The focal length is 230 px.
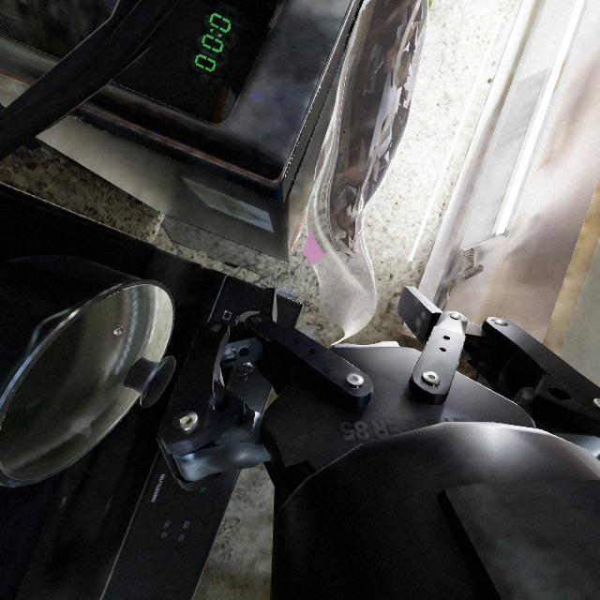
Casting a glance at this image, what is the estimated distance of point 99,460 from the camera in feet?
1.314

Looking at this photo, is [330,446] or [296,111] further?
[296,111]

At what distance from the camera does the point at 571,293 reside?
0.234 metres

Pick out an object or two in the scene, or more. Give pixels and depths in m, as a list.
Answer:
- glass pot lid [52,417]: 0.179 m

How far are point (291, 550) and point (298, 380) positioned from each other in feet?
0.148

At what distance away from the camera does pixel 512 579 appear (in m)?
0.023

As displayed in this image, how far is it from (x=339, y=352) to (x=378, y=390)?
0.021 meters

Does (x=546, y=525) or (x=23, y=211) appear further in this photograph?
(x=23, y=211)

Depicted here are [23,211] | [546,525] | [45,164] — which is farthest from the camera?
[45,164]

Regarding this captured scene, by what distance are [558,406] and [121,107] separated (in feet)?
0.673

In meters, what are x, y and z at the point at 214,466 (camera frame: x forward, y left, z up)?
(0.069, 0.026, -0.050)

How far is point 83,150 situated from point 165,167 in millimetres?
113

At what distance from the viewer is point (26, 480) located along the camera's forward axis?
0.614ft

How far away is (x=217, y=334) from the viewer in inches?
4.01

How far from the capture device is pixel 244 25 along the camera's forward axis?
107 millimetres

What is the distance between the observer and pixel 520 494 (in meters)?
0.029

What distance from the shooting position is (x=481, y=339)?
0.364ft

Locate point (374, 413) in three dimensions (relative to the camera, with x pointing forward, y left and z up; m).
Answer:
(0.070, -0.023, -0.035)
